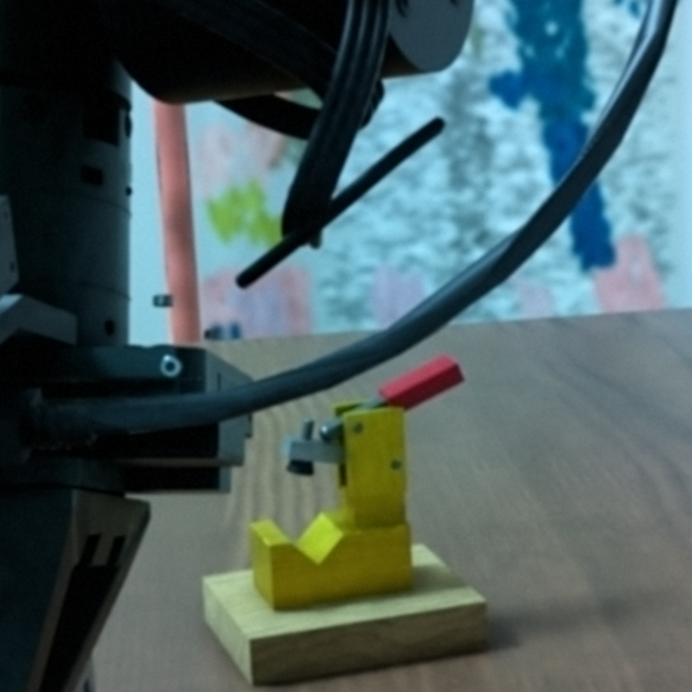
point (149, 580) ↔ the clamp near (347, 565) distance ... 4.8 in
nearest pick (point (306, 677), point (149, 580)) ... point (306, 677)
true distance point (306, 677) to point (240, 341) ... 21.2 in
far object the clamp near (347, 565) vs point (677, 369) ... point (677, 369)
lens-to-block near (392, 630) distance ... 27.7 in
